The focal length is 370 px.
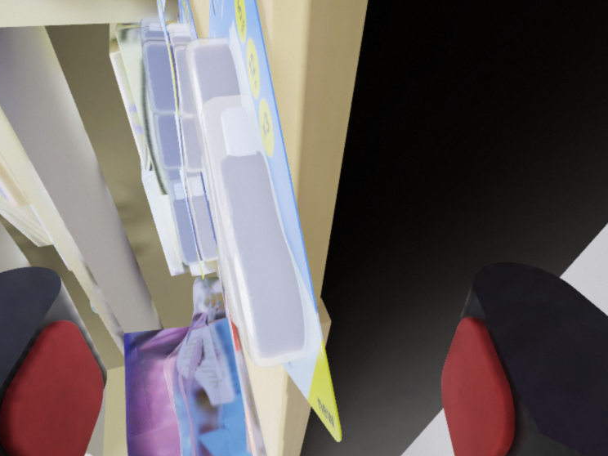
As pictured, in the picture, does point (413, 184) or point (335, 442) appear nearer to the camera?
point (413, 184)

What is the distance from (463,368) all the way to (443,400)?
2.0cm

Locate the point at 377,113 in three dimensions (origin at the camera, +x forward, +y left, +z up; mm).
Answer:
(129, -26, 40)

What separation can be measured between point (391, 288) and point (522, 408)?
0.502 ft

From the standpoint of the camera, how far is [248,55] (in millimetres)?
107

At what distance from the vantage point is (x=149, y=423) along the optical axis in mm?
579

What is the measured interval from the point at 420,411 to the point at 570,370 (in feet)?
1.491

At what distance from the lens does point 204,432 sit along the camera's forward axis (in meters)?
0.552

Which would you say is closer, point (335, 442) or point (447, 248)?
point (447, 248)

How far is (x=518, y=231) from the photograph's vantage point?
0.220 m

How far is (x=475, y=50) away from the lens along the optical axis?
0.405ft

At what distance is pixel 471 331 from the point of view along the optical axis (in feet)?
0.279

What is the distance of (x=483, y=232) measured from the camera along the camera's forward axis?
208mm

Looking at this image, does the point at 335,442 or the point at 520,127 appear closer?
the point at 520,127

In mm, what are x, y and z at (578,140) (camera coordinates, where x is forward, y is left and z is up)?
(176, -131, 42)

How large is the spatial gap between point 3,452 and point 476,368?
96mm

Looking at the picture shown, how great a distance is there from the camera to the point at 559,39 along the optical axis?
0.432 feet

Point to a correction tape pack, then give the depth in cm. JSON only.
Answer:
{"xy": [267, 247], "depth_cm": 10.2}
